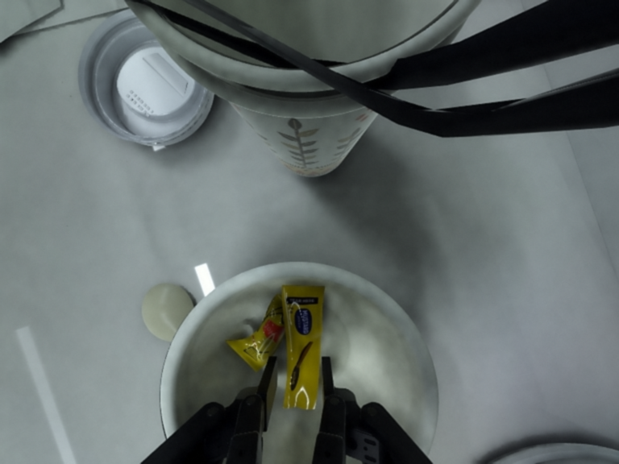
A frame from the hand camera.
Input: End effector frame, image vertical: up or down toward the spot at <398, 200>?
Output: Move up in the image.
Input: Break down the path from the hand to the spot at <387, 188> into its three gripper-frame parts.
Output: Roughly 0.072 m to the right, 0.140 m up and 0.007 m forward.
Input: how much up/down does the arm need to go, in the gripper's frame, to face the spot at <60, 232> straight on
Output: Estimate: 0.104 m up.
Input: Approach-axis distance from fingertips to the spot at <398, 200>, please.
Output: About 0.007 m along the axis.
Input: If I wanted my jaws lined up with the spot at <60, 232>, how far would I slide sideways?
Output: From here, 0.200 m to the left.
Input: Find the left/right offset of the spot at <398, 200> relative to the tips of the gripper.
Output: Roughly 0.081 m to the right.
